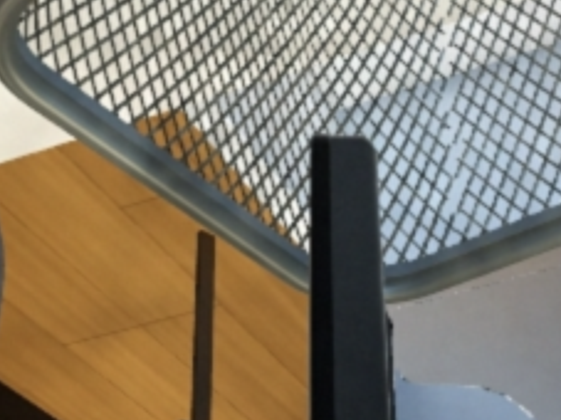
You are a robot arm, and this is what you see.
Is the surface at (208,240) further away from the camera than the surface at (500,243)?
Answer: Yes
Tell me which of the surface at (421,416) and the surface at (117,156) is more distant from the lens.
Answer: surface at (117,156)
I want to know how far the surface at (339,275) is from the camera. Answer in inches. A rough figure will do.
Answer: 5
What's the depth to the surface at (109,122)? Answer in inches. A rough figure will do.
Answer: 8
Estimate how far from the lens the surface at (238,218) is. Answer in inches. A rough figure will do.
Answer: 9
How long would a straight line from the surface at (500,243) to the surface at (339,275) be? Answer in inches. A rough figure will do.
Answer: 4
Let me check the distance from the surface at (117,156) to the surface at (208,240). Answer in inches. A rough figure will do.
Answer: 32
